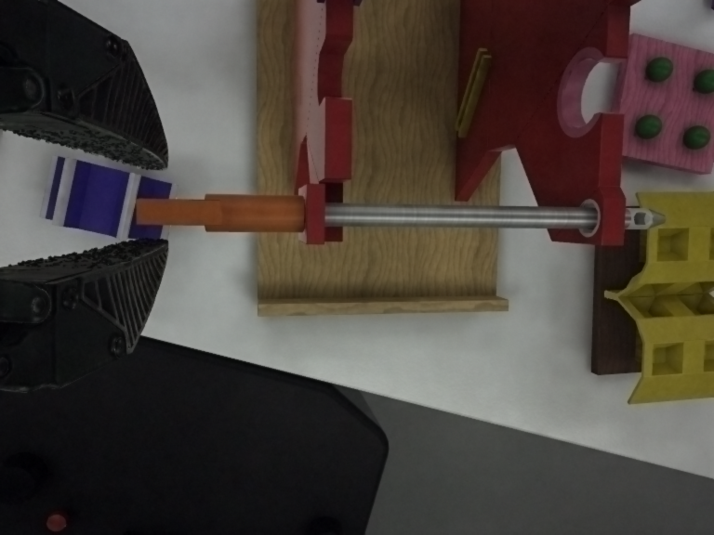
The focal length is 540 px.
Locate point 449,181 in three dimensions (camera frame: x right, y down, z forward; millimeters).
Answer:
(64, -60, 375)

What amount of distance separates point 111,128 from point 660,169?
414mm

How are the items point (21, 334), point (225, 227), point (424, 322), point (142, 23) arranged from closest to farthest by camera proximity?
point (21, 334)
point (225, 227)
point (142, 23)
point (424, 322)

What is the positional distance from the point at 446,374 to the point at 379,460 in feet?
1.822

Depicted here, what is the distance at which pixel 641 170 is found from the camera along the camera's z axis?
0.418 metres

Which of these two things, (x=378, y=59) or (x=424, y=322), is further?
(x=424, y=322)

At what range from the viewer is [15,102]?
10.5cm

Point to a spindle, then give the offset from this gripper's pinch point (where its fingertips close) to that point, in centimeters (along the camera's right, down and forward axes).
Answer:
(432, 218), offset (10.3, 0.4, 1.5)

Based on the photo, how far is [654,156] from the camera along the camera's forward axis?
0.405 m

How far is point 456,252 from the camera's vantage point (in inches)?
15.01

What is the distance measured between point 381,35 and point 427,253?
5.86 inches

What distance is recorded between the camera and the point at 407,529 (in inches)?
49.49

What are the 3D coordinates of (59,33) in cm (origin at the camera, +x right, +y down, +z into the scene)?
(-6.4, -5.0, 11.6)

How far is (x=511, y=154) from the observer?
1.303 ft

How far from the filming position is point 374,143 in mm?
363

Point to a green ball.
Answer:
(699,132)

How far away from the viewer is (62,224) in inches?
11.37

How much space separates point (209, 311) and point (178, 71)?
16.0cm

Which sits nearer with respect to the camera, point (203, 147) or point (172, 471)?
point (203, 147)
